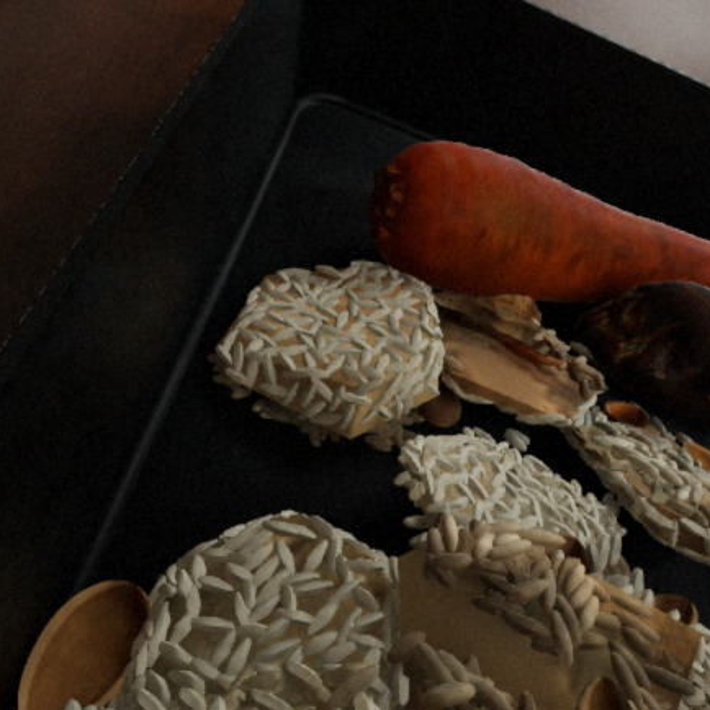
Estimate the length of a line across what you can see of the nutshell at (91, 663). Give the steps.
Real size ≈ 1.3 cm
Edge pixels: (45, 625), (122, 688)
Size in pixels = √((122 − 45)² + (688 − 625)²) = 99 px
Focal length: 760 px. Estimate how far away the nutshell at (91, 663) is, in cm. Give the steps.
Depth = focal length × real size / size in pixels = 760 × 1.3 / 99 = 10.0 cm
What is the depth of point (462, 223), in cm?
15.2
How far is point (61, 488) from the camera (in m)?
0.095
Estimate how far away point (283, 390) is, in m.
0.133
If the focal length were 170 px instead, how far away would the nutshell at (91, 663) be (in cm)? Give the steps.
Depth = focal length × real size / size in pixels = 170 × 1.3 / 99 = 2.2 cm
